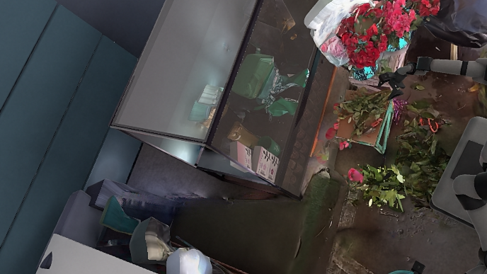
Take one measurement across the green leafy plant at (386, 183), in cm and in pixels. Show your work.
True span ~ 24.2 cm
Endpoints: (368, 205), (398, 170)
Span in pixels = sqrt((398 - 368)**2 + (205 - 170)**2) = 46 px
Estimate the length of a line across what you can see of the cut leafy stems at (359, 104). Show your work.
True span ~ 22.3 cm
Endpoints: (351, 92), (375, 126)
Span in pixels = sqrt((375 - 351)**2 + (126 - 92)**2) = 42 px
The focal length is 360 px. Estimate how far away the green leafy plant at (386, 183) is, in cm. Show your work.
Depth = focal length * true span / span in pixels = 360 * 24.2 / 46 = 189.4 cm
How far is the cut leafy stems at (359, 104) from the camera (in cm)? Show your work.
Depth = focal length * true span / span in pixels = 360 * 22.3 / 42 = 191.1 cm
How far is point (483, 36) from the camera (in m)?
1.702
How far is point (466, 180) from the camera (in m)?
1.231
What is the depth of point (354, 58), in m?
1.553
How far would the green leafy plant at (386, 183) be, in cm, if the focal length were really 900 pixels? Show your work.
Depth = focal length * true span / span in pixels = 900 * 24.2 / 46 = 473.5 cm
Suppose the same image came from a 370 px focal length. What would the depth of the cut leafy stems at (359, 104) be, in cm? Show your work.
Depth = focal length * true span / span in pixels = 370 * 22.3 / 42 = 196.5 cm
